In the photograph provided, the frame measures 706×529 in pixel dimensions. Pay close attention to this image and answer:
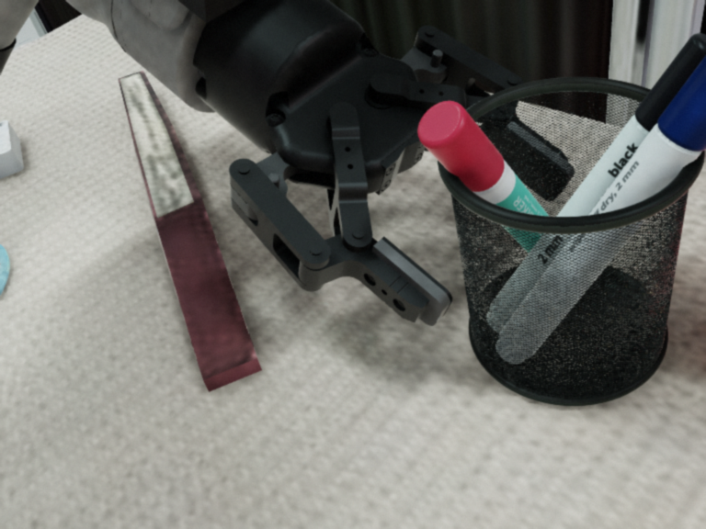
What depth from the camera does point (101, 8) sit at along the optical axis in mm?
325

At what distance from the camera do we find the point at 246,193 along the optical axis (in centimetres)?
27.3

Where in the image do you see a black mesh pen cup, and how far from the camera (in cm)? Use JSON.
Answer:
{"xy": [582, 385], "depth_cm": 27.8}

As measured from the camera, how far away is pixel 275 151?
303 mm

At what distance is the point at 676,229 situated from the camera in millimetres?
229

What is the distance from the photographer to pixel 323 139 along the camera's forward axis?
29.3 centimetres

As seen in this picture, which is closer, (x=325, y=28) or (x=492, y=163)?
(x=492, y=163)

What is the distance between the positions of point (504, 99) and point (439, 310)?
87mm

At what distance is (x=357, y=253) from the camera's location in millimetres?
272

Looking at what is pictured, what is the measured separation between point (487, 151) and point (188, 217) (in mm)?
225

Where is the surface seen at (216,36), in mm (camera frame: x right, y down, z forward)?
(-60, -100, 295)

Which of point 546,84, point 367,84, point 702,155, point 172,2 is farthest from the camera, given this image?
point 367,84

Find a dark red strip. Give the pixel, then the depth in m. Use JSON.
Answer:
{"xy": [180, 229], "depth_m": 0.395}

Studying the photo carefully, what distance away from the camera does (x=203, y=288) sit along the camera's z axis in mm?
354

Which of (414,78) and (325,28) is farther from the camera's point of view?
(414,78)

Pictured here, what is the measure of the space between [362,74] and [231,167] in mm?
82

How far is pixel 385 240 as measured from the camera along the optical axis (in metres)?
0.27

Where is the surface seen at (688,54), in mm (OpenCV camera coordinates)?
(106, -67, 213)

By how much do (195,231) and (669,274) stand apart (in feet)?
0.83
